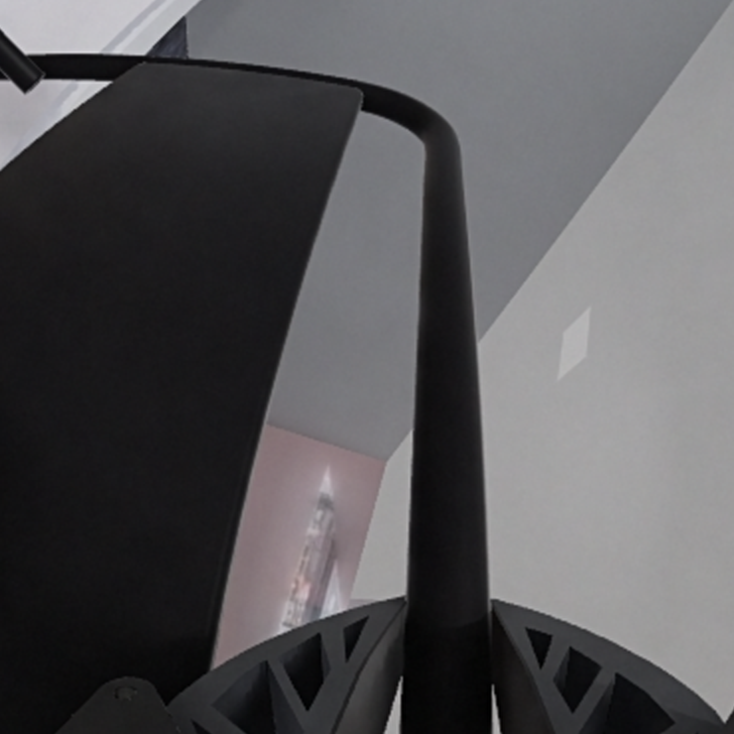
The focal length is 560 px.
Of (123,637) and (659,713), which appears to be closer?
(659,713)

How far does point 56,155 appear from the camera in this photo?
0.598 feet

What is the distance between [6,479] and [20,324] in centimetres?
4.6

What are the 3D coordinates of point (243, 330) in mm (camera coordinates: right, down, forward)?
(-31, -9, 135)

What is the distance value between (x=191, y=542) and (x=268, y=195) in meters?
0.123

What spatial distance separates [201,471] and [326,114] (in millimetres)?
189

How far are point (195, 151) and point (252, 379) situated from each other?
0.117 m

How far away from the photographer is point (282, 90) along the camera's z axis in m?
0.252

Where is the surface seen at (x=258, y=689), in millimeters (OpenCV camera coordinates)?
(-17, 47, 71)

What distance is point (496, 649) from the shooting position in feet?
0.298

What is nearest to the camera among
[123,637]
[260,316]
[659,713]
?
[659,713]

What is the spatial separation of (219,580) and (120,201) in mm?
130

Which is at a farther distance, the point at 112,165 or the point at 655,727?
the point at 112,165

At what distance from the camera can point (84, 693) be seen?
2.88 inches

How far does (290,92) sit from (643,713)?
0.276 m

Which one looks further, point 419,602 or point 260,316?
point 260,316

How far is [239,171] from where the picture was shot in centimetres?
18.8

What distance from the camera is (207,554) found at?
9.5 centimetres

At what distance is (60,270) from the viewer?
0.139 m

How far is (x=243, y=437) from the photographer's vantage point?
0.114m

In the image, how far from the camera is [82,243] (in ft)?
0.488

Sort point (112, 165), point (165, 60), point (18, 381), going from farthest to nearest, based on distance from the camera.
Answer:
point (165, 60)
point (112, 165)
point (18, 381)

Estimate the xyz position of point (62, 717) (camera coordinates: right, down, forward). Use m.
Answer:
(-0.051, 0.056, 0.069)
